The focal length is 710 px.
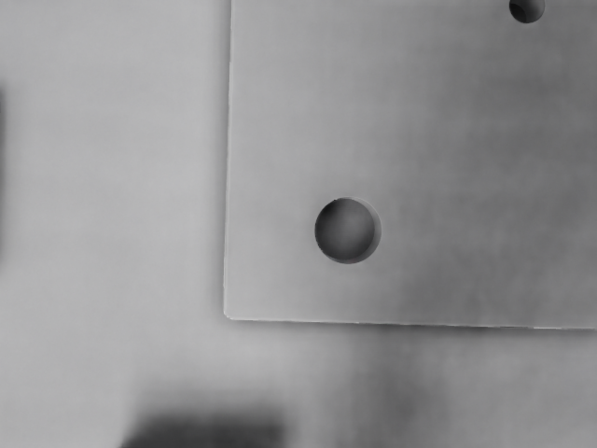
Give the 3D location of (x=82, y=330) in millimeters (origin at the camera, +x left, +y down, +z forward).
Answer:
(59, 29, 194)

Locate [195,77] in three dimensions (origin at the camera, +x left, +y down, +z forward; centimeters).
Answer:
(2.8, -4.0, 19.3)

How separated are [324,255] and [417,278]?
24mm

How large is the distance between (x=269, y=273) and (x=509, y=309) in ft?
0.204

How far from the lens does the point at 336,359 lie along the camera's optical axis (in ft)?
0.641

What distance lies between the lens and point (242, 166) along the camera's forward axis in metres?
0.180

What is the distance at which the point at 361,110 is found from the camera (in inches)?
7.12

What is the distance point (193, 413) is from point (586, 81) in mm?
135

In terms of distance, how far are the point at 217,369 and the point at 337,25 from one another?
96 millimetres

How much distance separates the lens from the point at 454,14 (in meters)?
0.181

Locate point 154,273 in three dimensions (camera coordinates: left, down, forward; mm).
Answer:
(39, 14, 194)

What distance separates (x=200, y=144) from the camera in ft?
0.636

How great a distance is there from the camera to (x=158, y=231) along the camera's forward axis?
0.194 meters

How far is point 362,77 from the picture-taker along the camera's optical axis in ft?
0.593

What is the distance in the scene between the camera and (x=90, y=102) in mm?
193

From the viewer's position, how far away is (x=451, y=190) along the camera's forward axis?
181 mm

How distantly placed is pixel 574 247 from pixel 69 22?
0.146 meters

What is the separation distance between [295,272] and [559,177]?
7.1 cm
